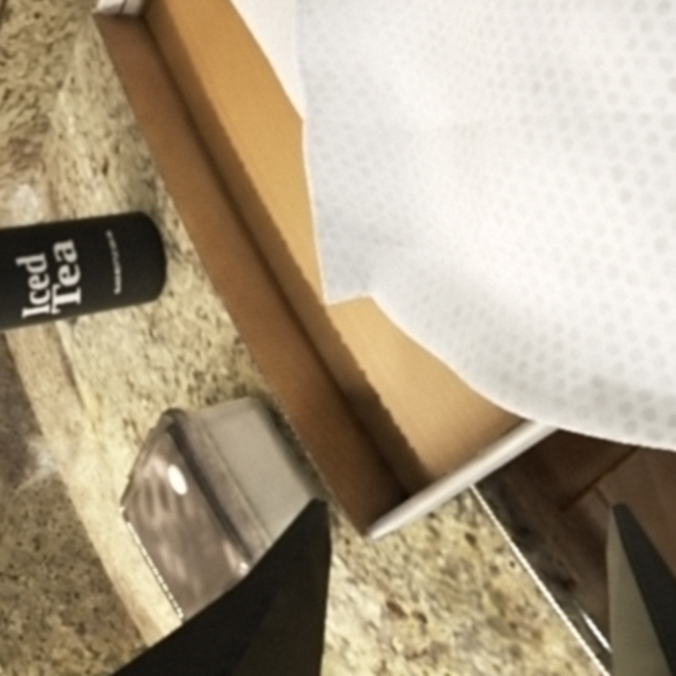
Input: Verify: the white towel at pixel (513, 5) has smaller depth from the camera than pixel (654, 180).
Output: No.
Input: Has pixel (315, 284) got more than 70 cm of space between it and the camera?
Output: No.
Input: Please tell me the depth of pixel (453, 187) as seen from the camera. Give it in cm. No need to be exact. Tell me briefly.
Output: Looking through the camera, pixel (453, 187) is about 25 cm away.
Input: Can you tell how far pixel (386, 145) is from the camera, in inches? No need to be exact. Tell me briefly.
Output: Measured from the camera, pixel (386, 145) is 11 in away.
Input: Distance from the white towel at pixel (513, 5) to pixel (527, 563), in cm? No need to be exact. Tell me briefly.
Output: As the crow flies, pixel (527, 563) to the white towel at pixel (513, 5) is 26 cm.
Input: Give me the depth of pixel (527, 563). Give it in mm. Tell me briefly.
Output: The camera is separated from pixel (527, 563) by 345 mm.
